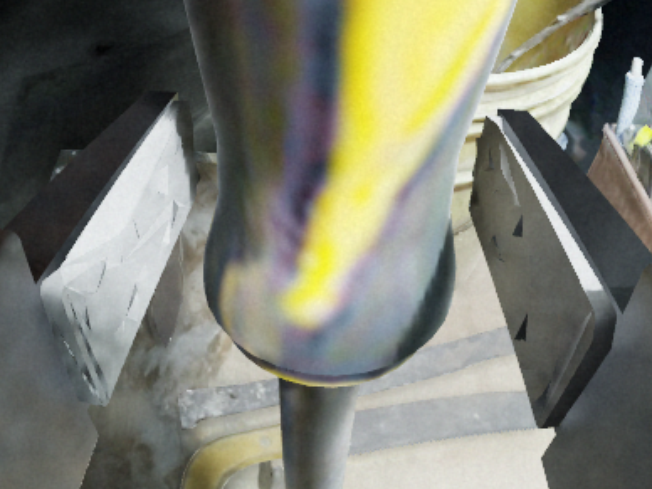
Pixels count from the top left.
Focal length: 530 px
### Give me the range from the camera to the yellow handled pruning saw seen at <506, 410>. Measure in cm. Format: JSON
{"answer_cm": 55.4}

### Give me the range from the camera to point <348, 410>. Measure in cm. Format: JSON
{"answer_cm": 10.7}

### Give me the range from the camera to point <123, 466>. Measure in cm. Format: JSON
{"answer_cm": 51.1}

### Give me the range from the camera to point <165, 328>. Measure in cm. Format: JSON
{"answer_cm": 58.8}

### Give me the range from the camera to point <63, 446>. Measure in cm. Format: JSON
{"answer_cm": 3.9}

### Give me the range from the camera to point <486, 172>. Measure in cm. Format: JSON
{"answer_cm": 6.4}

### Say the depth of point <641, 108>. Measure in cm. Format: JSON
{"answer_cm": 76.6}

